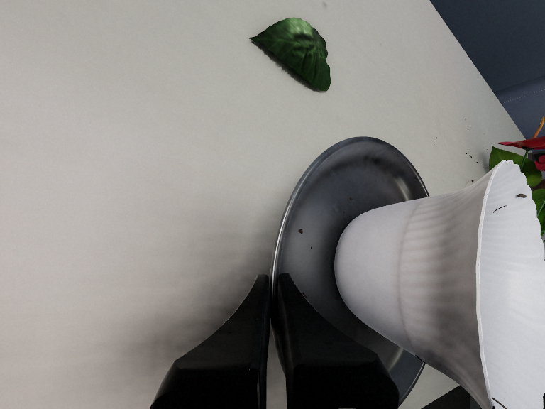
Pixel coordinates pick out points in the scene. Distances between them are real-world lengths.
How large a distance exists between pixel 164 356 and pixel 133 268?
6.1 centimetres

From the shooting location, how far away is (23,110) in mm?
114

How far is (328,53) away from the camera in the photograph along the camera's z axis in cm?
24.3

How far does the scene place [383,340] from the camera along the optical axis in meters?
0.184

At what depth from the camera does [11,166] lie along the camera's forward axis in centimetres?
11.0

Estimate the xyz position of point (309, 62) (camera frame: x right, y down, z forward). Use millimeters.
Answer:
(35, -134, 210)

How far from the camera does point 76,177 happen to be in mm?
123

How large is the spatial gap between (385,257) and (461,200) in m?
0.042

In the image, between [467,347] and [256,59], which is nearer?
[467,347]

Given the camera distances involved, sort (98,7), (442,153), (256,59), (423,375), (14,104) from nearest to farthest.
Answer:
(14,104) → (98,7) → (256,59) → (423,375) → (442,153)

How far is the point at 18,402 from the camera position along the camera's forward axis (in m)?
0.107

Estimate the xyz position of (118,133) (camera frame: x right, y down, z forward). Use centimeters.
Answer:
(-9.4, -4.3, 13.5)

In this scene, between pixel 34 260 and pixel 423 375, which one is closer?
pixel 34 260

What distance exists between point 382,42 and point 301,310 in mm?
372

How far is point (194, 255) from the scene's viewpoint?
0.508ft

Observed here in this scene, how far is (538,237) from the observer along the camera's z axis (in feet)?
0.448

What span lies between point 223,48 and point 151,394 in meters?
0.247
